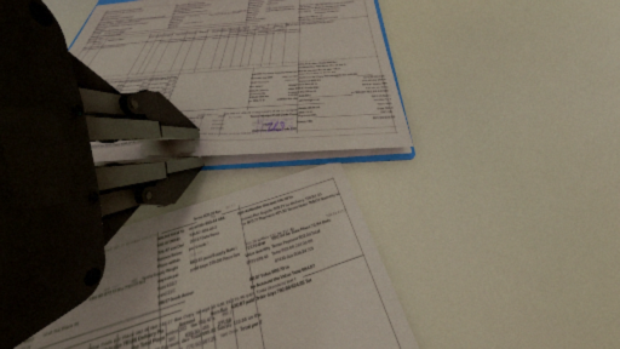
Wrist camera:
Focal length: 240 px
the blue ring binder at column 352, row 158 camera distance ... 16.0 cm
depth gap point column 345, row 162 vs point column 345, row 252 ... 2.6 cm
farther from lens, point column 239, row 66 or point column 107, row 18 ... point column 107, row 18
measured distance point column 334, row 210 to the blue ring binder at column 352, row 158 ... 3.9 cm
